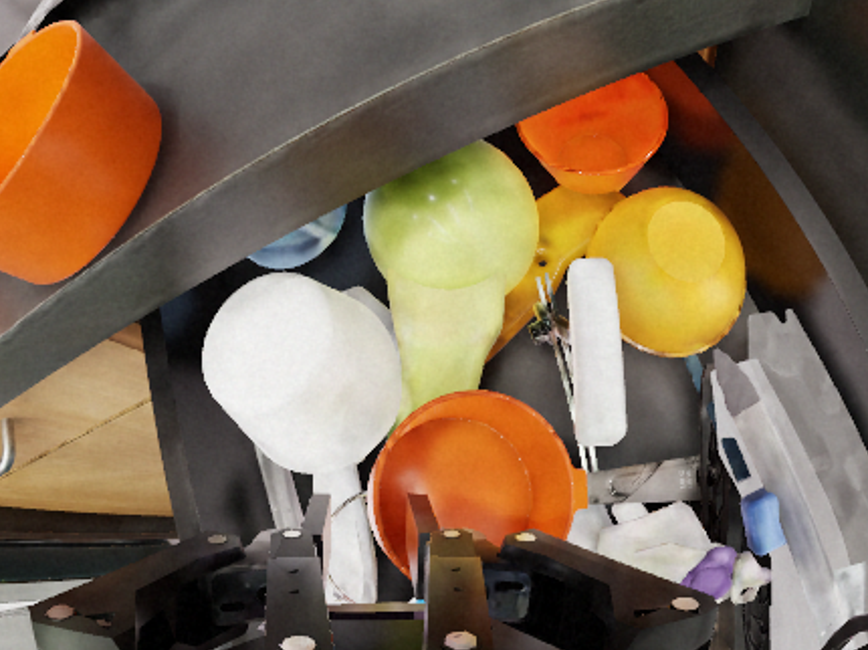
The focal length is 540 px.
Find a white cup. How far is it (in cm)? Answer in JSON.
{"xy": [269, 338], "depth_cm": 21.0}
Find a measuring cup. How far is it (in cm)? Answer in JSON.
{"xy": [41, 146], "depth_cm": 12.5}
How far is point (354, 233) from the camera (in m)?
0.29
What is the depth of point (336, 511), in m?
0.23
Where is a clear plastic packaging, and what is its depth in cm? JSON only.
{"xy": [816, 578], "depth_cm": 13.1}
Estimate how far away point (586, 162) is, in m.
0.25
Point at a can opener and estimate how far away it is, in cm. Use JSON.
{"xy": [608, 428], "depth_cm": 17.7}
